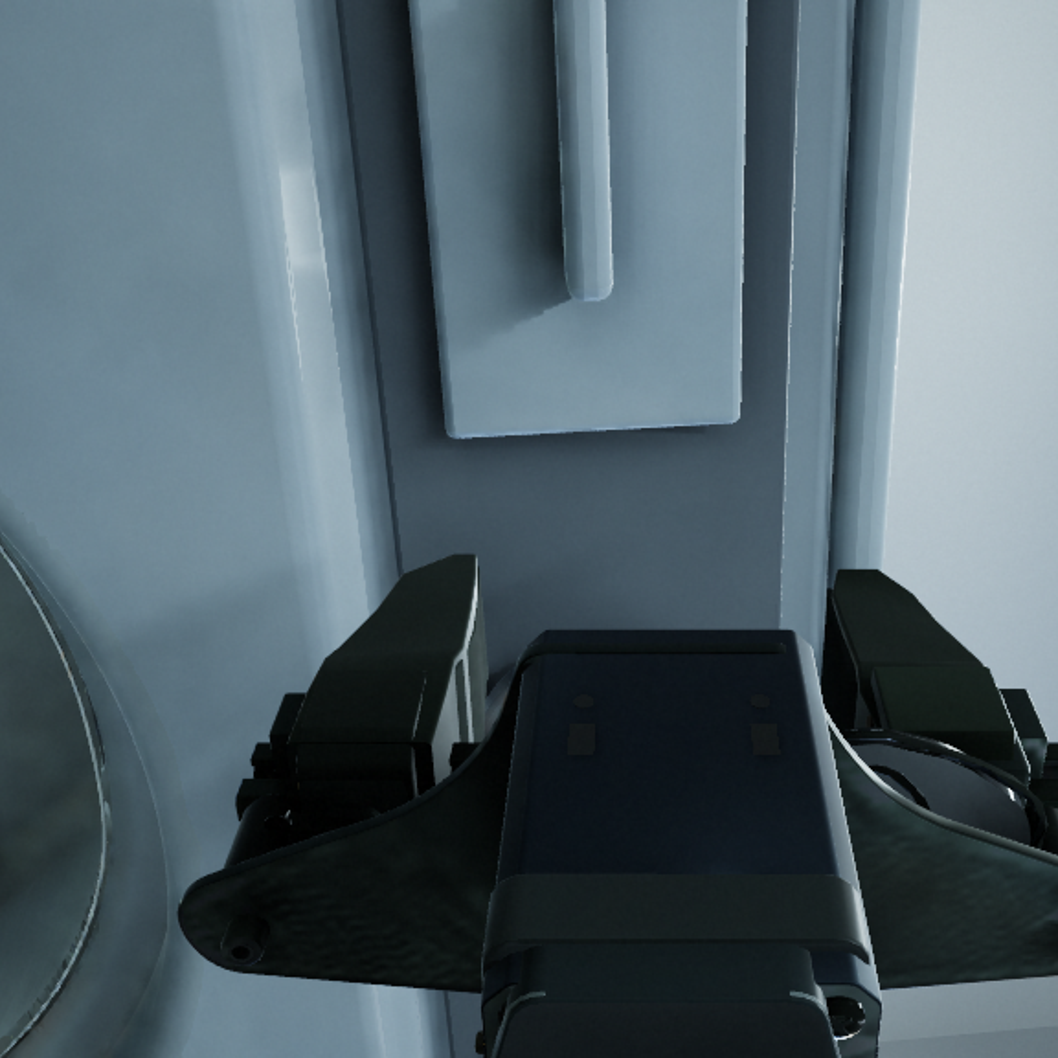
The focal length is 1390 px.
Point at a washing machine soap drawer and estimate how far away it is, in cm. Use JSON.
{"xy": [641, 164], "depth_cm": 21.2}
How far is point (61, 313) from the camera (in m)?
0.204
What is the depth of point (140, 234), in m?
0.200
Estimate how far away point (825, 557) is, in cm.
25.6
